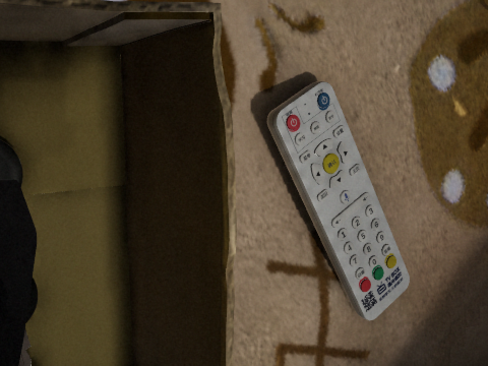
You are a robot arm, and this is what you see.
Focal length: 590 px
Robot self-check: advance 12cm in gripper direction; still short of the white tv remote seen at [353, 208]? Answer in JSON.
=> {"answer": true}
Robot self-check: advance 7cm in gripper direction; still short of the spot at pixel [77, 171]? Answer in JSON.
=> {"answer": true}
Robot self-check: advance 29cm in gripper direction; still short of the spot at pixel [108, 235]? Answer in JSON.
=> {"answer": false}
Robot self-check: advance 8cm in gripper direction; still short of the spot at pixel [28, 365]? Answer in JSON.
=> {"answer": false}
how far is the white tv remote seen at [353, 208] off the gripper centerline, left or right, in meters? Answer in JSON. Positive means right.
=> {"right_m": 0.065}
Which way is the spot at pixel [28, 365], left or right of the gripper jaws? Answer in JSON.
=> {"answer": "left"}
